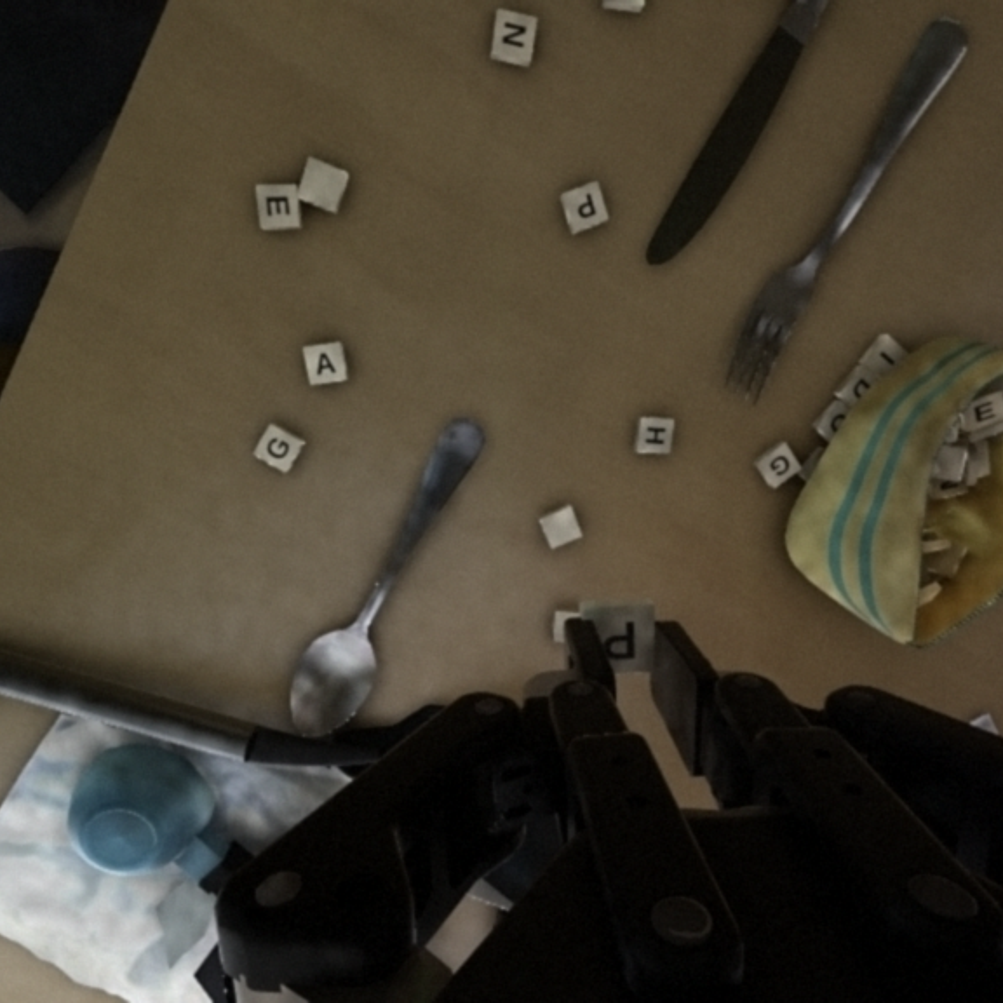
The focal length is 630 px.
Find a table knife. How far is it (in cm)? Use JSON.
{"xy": [737, 141], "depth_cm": 31.3}
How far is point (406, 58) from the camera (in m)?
0.295
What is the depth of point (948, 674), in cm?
39.9
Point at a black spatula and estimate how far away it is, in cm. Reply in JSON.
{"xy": [173, 714], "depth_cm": 32.7}
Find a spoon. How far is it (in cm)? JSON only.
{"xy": [314, 690], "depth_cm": 35.3}
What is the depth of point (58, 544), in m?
0.331
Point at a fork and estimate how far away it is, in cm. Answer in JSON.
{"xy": [930, 51], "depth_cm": 31.3}
